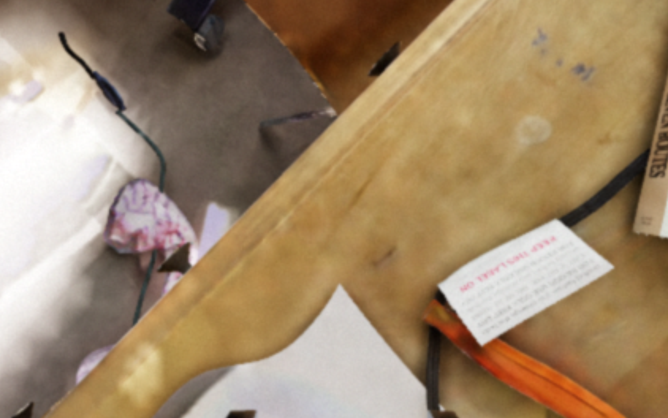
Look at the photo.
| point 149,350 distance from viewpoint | 20.7 centimetres |
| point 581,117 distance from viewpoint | 19.7 centimetres |
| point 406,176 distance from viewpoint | 19.8 centimetres |
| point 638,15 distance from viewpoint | 19.2 centimetres |
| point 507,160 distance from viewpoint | 19.8 centimetres |
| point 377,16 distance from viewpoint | 51.5 centimetres |
